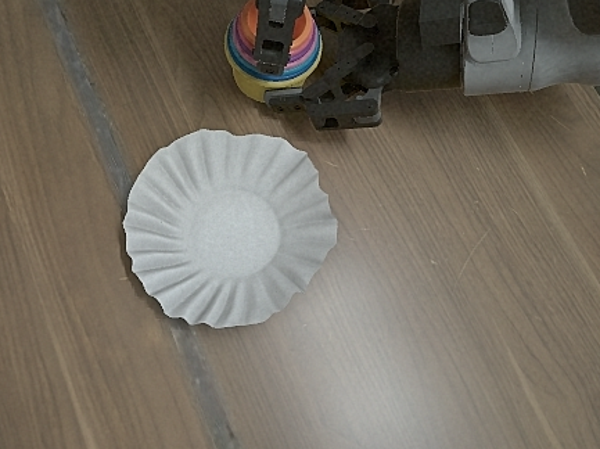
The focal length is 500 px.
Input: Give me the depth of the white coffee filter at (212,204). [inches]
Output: 17.2
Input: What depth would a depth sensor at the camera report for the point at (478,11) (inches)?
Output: 13.7
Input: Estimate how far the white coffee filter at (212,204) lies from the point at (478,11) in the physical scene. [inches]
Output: 9.7
